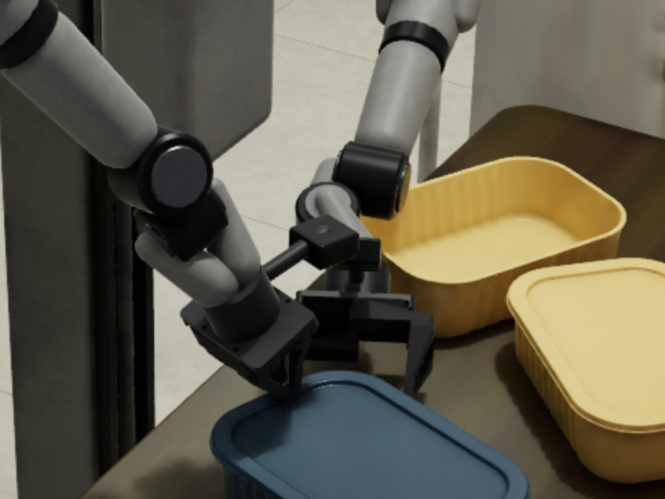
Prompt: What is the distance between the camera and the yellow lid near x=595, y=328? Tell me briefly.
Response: Its depth is about 2.01 m.

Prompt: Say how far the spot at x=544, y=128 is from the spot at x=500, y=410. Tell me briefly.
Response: About 0.52 m.

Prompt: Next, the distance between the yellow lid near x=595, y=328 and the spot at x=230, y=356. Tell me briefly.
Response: Looks like 0.35 m.

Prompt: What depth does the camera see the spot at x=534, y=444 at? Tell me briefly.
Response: Estimated at 1.98 m.

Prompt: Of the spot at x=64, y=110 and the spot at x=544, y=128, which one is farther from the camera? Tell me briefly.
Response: The spot at x=544, y=128, by depth.

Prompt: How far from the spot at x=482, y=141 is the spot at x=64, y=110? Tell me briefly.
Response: Approximately 0.84 m.

